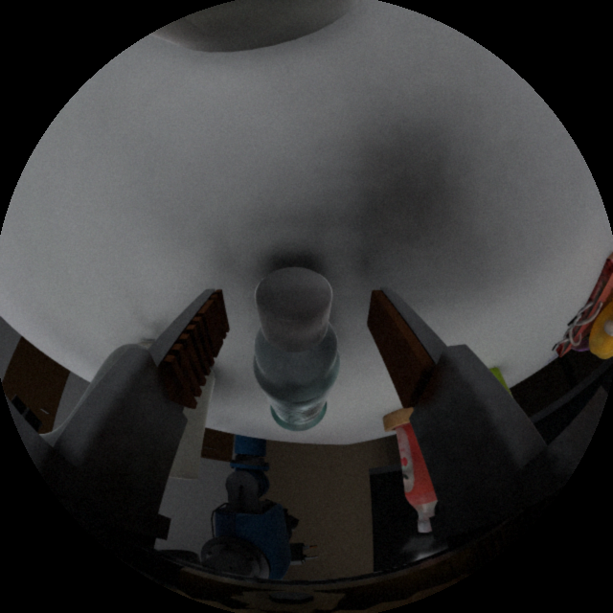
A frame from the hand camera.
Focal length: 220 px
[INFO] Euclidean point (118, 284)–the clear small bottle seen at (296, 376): 11.0 centimeters.
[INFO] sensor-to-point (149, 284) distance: 9.2 centimeters.
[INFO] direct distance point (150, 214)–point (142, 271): 3.4 centimeters.
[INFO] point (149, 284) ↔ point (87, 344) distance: 16.8 centimeters.
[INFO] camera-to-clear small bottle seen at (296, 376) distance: 8.1 centimeters.
